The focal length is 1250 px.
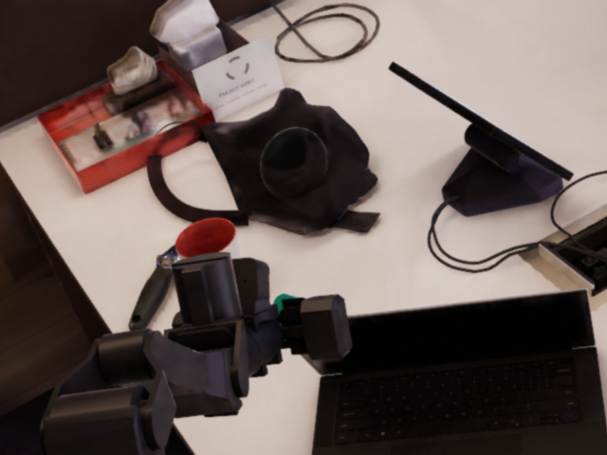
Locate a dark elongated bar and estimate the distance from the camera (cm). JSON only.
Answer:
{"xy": [116, 106], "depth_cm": 220.8}

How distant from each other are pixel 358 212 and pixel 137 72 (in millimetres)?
587

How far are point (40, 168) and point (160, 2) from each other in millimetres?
404

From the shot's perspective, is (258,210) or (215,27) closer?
(258,210)

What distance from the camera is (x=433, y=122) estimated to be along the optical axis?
6.502ft

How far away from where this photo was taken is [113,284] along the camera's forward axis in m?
1.853

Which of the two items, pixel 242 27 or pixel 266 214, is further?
pixel 242 27

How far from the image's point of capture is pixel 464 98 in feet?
6.614

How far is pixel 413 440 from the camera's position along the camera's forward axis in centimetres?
145.4

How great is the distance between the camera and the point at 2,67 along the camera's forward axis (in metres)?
2.250

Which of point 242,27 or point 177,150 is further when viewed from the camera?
point 242,27

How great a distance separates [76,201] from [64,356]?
87.4 centimetres

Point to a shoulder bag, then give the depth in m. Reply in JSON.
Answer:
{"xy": [280, 153], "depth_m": 1.836}

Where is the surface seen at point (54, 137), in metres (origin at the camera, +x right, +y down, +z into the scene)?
(-0.444, -0.160, 2.229)

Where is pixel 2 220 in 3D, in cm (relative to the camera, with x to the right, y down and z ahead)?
(-62.9, -1.5, 261.1)

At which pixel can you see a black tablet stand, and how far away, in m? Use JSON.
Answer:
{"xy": [488, 172], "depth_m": 1.774}

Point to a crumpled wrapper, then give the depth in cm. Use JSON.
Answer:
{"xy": [146, 70], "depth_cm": 221.9}

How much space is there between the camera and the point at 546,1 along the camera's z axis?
2192mm

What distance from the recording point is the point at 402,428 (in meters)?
1.472

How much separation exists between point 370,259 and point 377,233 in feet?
0.184

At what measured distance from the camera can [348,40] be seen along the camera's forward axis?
2255 millimetres
